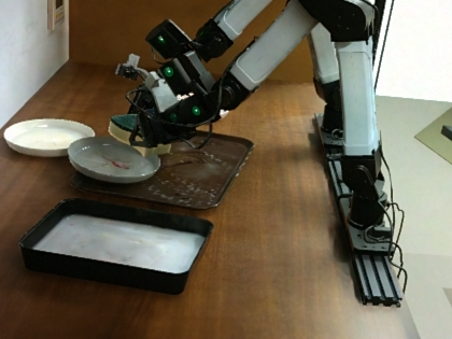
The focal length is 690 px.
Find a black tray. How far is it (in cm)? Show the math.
Location: (113, 256)
Endpoints: (30, 229), (200, 259)
Apparent size = √((200 - 30)² + (259 - 229)²) = 173 px
Physical size ≈ 27.6 cm
Distance from the camera = focal length · physical size / apparent size = 690 · 27.6 / 173 = 110.1 cm
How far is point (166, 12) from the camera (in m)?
2.108
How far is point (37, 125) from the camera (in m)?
1.568
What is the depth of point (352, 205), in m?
1.224
